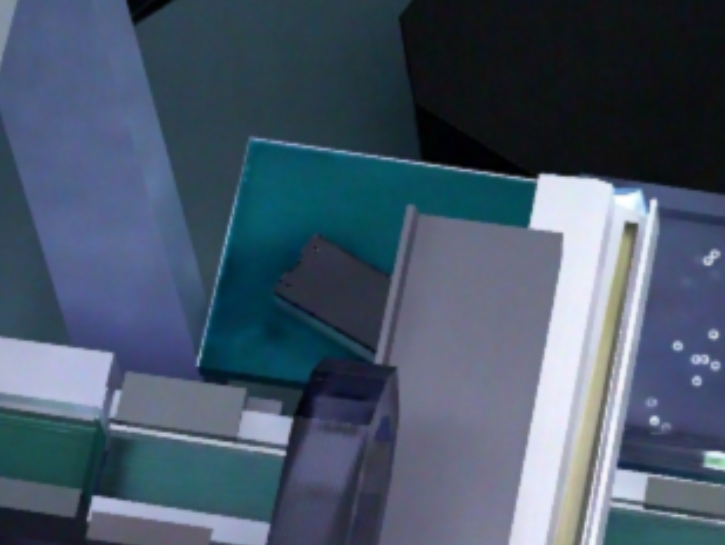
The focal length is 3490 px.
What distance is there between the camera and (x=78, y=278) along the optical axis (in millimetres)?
2302

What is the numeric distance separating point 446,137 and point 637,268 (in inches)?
39.18

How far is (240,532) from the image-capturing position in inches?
90.18

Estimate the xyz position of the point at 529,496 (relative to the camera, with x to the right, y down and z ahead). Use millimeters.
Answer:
(93, 126, 1957)

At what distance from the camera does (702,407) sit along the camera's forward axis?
231.3cm

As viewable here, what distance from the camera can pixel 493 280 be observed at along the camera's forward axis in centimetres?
201.3

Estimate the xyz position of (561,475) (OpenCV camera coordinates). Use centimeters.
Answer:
(11.3, 11.5, 197.4)

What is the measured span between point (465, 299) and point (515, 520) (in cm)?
13.8

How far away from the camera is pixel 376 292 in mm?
2348

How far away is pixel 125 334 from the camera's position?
93.38 inches

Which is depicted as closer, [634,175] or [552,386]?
[552,386]

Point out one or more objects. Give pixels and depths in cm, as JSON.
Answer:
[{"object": "notched rectangular plate", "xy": [346, 299], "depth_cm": 234.8}]

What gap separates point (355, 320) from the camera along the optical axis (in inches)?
92.13

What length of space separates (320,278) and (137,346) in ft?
0.447

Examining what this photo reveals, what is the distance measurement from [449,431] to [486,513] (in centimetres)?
5.4

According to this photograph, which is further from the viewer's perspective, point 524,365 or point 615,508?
point 615,508

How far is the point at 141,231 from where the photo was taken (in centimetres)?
220.0

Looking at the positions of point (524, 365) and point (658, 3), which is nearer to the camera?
point (524, 365)
